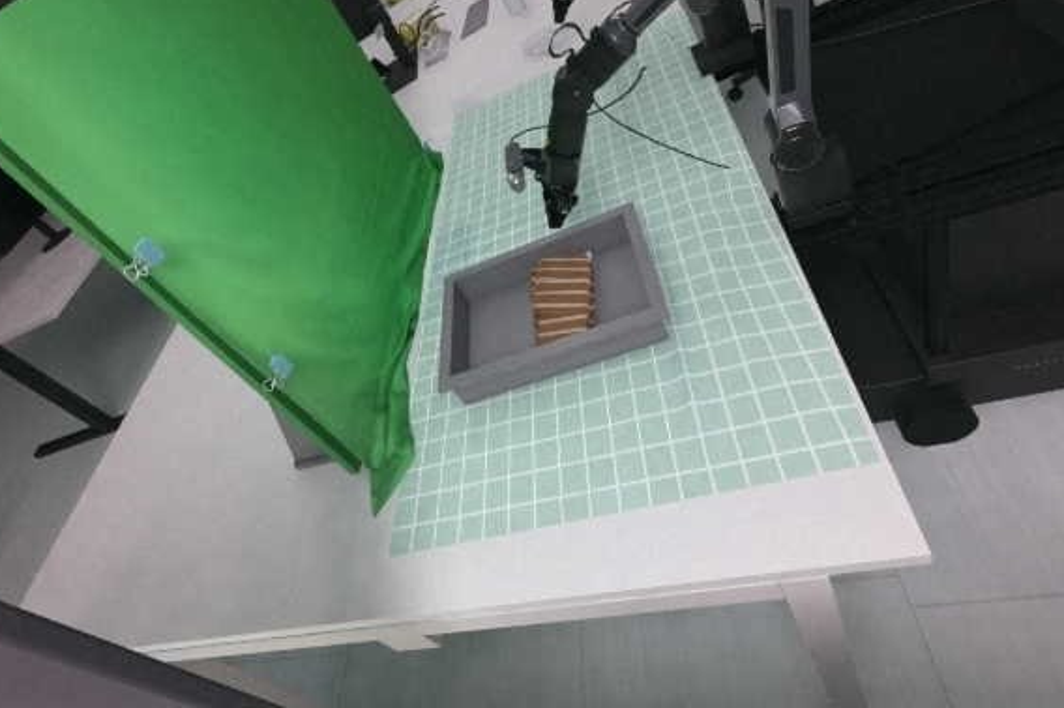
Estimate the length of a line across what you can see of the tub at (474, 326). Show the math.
Real size ≈ 37.2 cm
Opposite edges: (440, 340), (655, 268)
Apparent size = √((655 - 440)² + (340 - 268)²) = 227 px
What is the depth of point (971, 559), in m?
1.177
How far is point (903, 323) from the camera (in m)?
1.290
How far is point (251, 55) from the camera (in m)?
1.073
